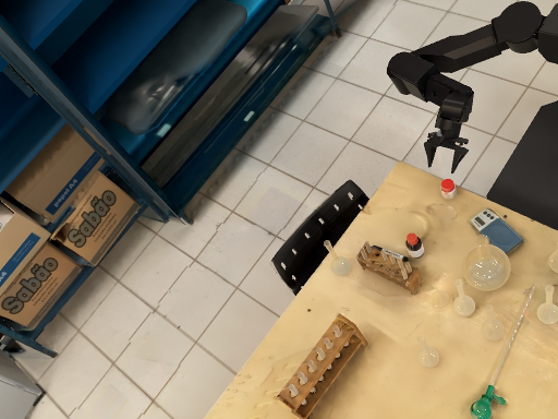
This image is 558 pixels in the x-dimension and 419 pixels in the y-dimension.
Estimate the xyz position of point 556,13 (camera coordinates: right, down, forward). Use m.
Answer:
(0.768, -0.542, 1.725)

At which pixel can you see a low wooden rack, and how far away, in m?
[396, 272], 1.787 m

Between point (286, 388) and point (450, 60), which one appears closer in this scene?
point (286, 388)

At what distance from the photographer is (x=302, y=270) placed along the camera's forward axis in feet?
6.939

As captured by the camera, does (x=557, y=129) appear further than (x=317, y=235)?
Yes

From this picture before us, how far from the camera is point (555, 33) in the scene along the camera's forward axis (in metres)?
1.692

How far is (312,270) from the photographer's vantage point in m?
2.150

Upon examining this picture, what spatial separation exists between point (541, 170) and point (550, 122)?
23.7 cm

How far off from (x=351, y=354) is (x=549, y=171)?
49.54 inches

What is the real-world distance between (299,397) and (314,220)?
26.29 inches

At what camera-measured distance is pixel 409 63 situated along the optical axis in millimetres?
1920

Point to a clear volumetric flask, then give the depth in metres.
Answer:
[341, 264], 1.875 metres

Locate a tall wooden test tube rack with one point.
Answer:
(284, 397)

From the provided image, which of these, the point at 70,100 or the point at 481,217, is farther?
the point at 70,100

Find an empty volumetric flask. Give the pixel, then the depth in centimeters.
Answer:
(548,314), 160.5 centimeters

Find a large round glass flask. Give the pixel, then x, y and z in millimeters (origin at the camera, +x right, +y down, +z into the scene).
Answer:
[495, 266], at (577, 153, 1661)

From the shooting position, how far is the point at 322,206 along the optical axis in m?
2.095

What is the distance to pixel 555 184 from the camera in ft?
7.924

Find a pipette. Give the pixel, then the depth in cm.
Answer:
[484, 402], 156.1 cm

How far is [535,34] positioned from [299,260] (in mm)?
994

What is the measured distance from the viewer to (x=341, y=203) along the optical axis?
211.2 centimetres

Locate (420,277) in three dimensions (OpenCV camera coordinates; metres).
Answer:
(0.407, 0.197, 1.797)

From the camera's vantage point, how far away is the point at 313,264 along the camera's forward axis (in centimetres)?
214.8
